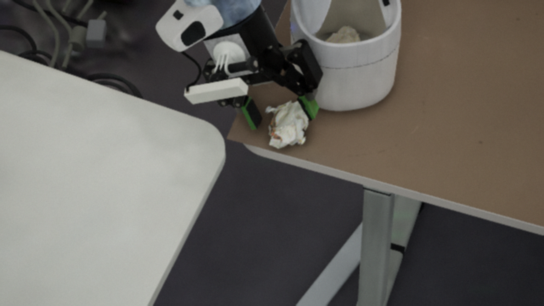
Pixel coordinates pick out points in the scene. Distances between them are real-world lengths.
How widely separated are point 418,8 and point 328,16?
13.5 centimetres

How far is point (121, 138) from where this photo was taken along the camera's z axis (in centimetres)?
199.8

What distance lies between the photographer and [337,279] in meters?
2.89

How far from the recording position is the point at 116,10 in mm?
3275

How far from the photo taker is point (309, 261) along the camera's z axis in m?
2.92

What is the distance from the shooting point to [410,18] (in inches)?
82.58

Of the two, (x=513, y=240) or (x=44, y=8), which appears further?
(x=44, y=8)

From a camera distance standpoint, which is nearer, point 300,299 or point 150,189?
point 150,189

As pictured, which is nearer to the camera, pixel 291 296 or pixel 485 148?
pixel 485 148

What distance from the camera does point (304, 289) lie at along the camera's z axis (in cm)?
289.1

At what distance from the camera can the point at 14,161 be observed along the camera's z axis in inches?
77.98

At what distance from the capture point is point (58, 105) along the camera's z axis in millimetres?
2028

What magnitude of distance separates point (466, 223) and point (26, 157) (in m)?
1.20

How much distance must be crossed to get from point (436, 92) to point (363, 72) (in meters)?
0.13

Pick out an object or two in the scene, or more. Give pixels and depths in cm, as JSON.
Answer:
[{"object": "crumpled paper ball", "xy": [282, 123], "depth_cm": 197.9}]

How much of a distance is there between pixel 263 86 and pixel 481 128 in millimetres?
286

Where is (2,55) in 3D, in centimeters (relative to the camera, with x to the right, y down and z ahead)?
(-35.8, -12.9, 207.6)

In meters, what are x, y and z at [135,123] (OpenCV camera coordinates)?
(-0.175, -0.038, 2.010)
